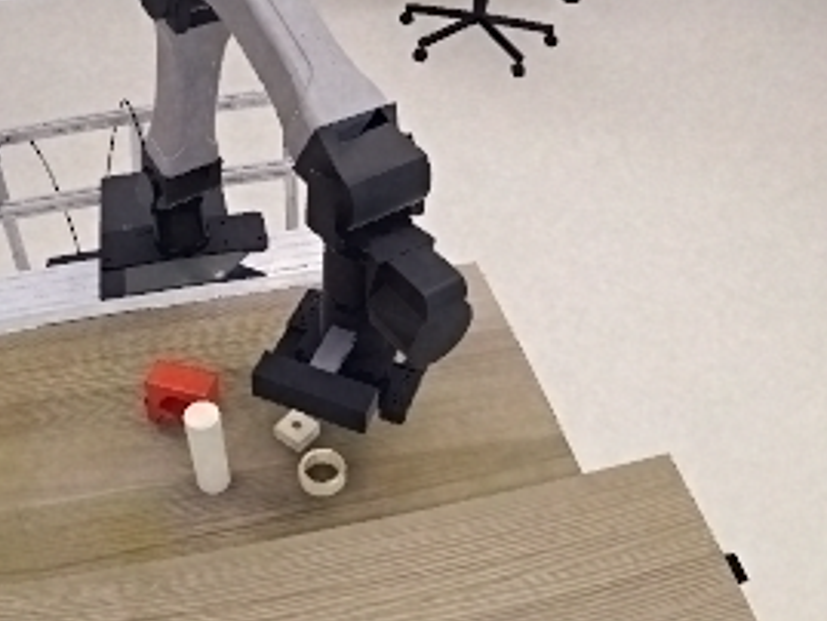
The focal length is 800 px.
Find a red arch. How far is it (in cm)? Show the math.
Position in the image: (192, 391)
Edges: (144, 382), (217, 382)
Apparent size = 217 - 144 = 73 px
True size ≈ 6.6 cm
Distance = focal length * true size / apparent size = 800 * 6.6 / 73 = 72.3 cm
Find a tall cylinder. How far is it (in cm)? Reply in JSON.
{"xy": [216, 474], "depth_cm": 66.9}
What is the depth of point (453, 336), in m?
0.558
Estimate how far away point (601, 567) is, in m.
0.493
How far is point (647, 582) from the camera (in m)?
0.484
